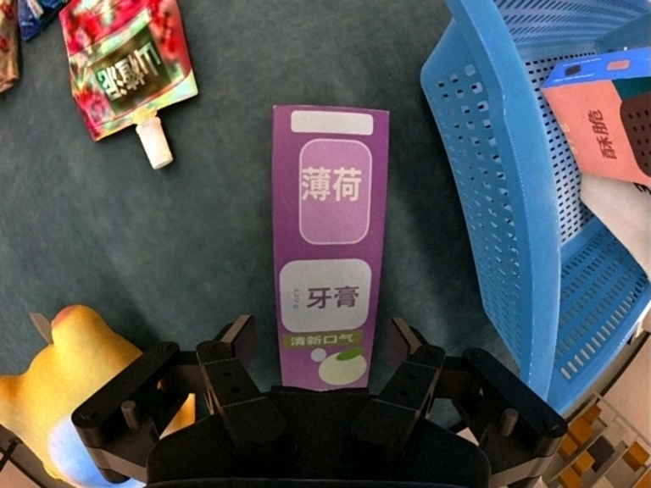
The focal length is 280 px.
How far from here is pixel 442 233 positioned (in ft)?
0.598

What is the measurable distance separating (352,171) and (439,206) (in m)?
0.081

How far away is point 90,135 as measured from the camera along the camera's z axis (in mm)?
130

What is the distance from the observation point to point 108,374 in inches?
4.37

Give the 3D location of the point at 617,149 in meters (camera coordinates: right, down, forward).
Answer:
(0.226, -0.073, 0.123)

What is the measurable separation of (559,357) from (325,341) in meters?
0.170

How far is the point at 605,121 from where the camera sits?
11.8 cm

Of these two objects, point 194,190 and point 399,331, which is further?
point 194,190

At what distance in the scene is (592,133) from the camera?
0.138 meters

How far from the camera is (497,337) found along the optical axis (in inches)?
8.78

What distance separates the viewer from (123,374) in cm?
6.9

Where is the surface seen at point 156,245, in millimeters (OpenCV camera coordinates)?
(-108, 1, 158)

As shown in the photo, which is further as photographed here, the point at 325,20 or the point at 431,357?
the point at 325,20

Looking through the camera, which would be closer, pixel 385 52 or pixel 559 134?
pixel 385 52

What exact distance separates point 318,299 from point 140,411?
0.100m

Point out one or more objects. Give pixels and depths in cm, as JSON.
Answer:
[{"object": "blue basket", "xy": [509, 105], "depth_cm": 5.7}, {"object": "purple box", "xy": [335, 196], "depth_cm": 13.0}, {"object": "spouted pouch", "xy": [116, 88], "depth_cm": 11.0}]

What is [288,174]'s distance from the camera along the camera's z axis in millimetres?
124

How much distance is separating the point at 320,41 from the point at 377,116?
0.223ft
